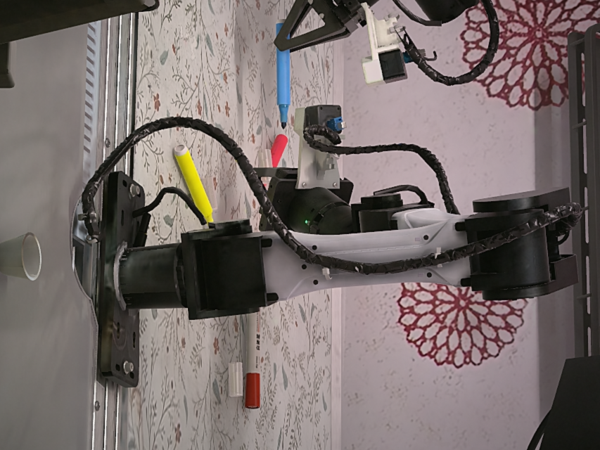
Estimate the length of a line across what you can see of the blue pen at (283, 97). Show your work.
Real size ≈ 8.7 cm
Edge pixels: (283, 51), (283, 129)
Apparent size = 129 − 51 = 78 px
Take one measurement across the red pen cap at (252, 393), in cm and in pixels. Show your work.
Real size ≈ 4.1 cm
Edge pixels: (252, 372), (252, 409)
Apparent size = 409 − 372 = 37 px
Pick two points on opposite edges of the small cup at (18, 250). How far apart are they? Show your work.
Real size ≈ 3.5 cm
Edge pixels: (18, 236), (18, 277)
Apparent size = 277 − 236 = 41 px
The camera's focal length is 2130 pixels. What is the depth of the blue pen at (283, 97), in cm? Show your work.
Depth = focal length × real size ÷ apparent size = 2130 × 8.7 ÷ 78 = 237.6 cm
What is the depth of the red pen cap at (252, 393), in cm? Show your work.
Depth = focal length × real size ÷ apparent size = 2130 × 4.1 ÷ 37 = 236.0 cm
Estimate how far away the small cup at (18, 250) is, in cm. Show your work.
Depth = focal length × real size ÷ apparent size = 2130 × 3.5 ÷ 41 = 181.8 cm
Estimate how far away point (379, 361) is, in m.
2.78
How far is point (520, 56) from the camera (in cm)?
282.7
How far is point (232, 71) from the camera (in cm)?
243.9
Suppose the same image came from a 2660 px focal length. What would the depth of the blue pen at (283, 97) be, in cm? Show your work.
Depth = focal length × real size ÷ apparent size = 2660 × 8.7 ÷ 78 = 296.7 cm
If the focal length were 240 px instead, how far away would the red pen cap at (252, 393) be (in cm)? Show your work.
Depth = focal length × real size ÷ apparent size = 240 × 4.1 ÷ 37 = 26.6 cm
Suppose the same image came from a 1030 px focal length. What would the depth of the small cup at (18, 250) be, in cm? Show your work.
Depth = focal length × real size ÷ apparent size = 1030 × 3.5 ÷ 41 = 87.9 cm
